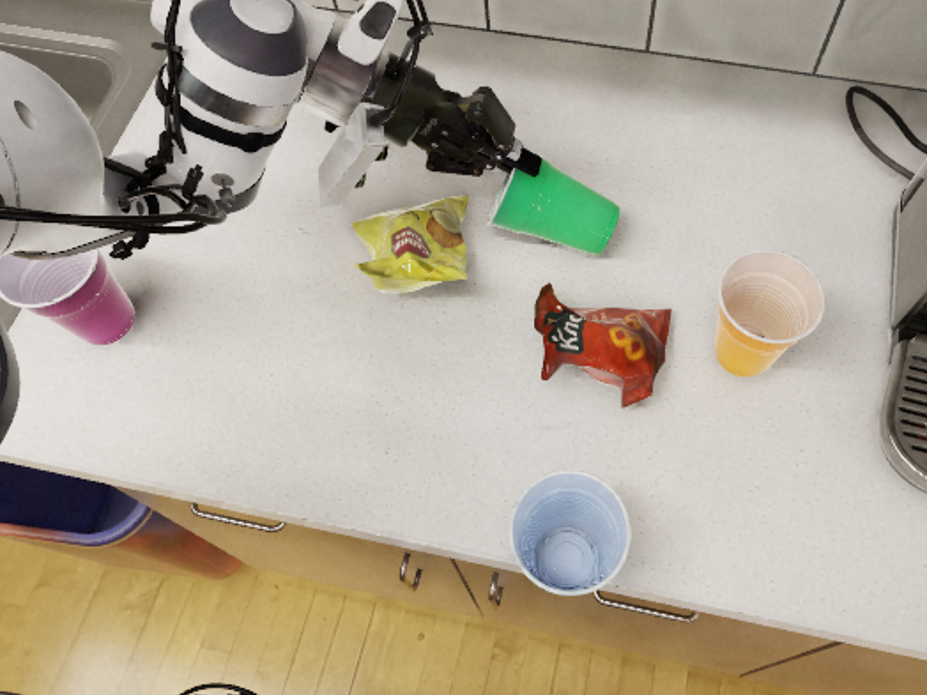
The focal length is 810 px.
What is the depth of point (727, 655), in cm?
116.5
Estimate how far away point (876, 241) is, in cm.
86.6
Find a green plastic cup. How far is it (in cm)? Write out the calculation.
Pixel: (547, 218)
Opposite edges: (500, 187), (617, 219)
Size in the image = √((617 − 500)² + (219 − 187)²) = 121 px
True size ≈ 12.4 cm
Distance = focal length × true size ÷ size in the image = 810 × 12.4 ÷ 121 = 83.0 cm
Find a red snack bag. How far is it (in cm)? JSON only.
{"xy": [625, 338], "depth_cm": 75.0}
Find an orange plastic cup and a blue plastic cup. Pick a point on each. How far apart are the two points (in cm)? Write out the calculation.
Orange plastic cup: at (759, 308), depth ≈ 79.0 cm
Blue plastic cup: at (579, 538), depth ≈ 72.1 cm
Gap in the image plane ≈ 27.1 cm
Depth gap = 79.0 − 72.1 = 6.9 cm
Distance = √(gap in the image plane² + depth gap²) = √(27.1² + 6.9²) = 28.0 cm
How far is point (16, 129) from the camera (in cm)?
39.7
